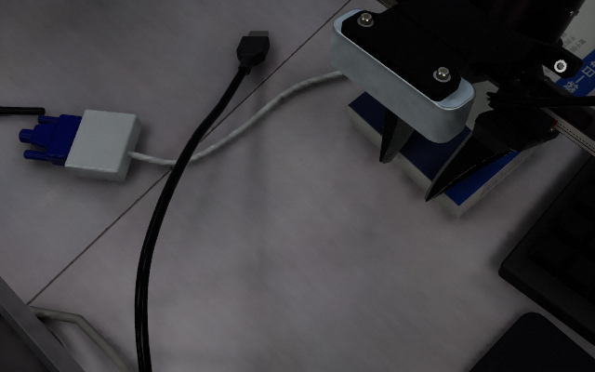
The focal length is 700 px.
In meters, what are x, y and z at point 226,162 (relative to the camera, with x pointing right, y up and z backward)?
(-0.048, 0.016, -0.465)

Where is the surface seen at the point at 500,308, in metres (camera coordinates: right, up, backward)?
(0.116, -0.070, -0.399)

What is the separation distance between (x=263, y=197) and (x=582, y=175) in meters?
0.194

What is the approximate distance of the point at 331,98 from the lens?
0.477 meters

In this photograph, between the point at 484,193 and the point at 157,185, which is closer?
the point at 484,193

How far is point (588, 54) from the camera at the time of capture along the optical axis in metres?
0.442

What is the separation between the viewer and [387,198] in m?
0.439

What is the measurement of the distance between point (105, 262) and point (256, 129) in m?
0.132

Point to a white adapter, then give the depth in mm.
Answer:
[85,139], 469 mm

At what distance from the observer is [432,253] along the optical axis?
0.419 meters

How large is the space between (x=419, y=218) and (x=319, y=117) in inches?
3.90

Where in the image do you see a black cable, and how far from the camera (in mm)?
(259, 46), 487 mm

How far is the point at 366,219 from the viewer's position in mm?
434

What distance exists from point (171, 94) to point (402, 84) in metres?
0.242

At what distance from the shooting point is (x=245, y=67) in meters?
0.473

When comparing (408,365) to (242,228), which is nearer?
(408,365)

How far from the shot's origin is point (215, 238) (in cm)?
44.2

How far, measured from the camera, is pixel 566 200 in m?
0.403

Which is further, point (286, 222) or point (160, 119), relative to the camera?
point (160, 119)
